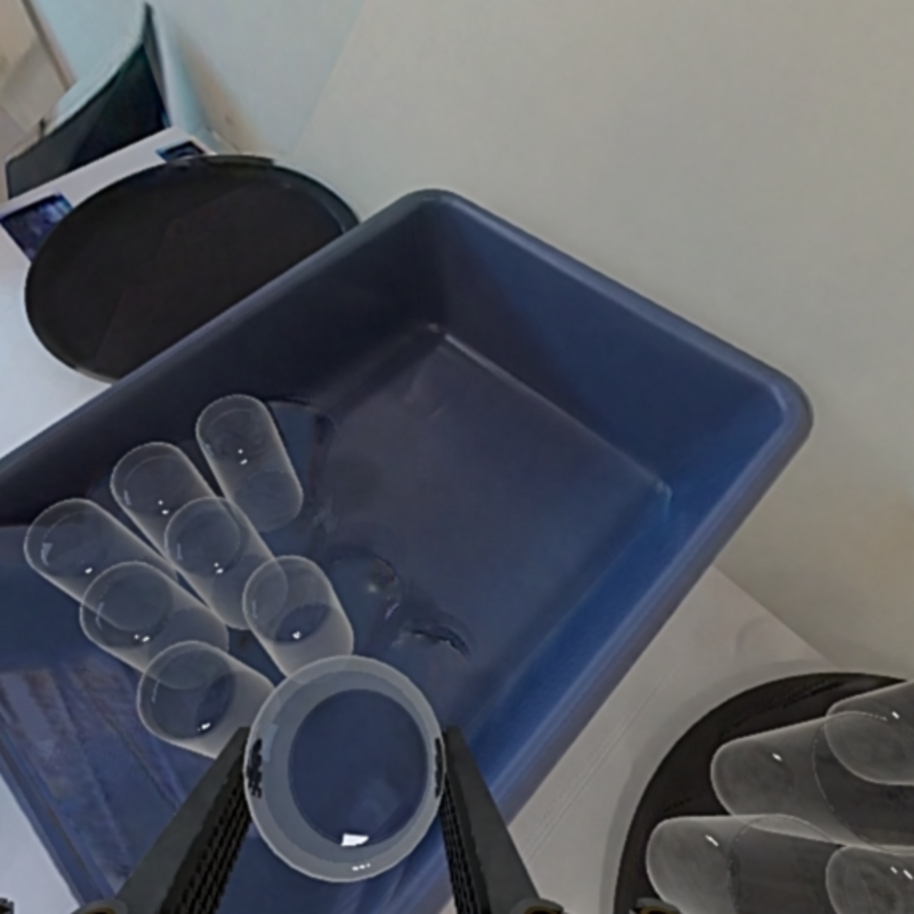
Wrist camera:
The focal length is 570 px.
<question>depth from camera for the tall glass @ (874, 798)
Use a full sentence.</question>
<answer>From where the picture was taken, the tall glass @ (874, 798) is about 12.5 inches away.</answer>
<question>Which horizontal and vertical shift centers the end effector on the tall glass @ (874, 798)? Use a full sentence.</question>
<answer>Lining the jaws up with the tall glass @ (874, 798) requires a translation of 11.3 inches right and 3.6 inches down.</answer>
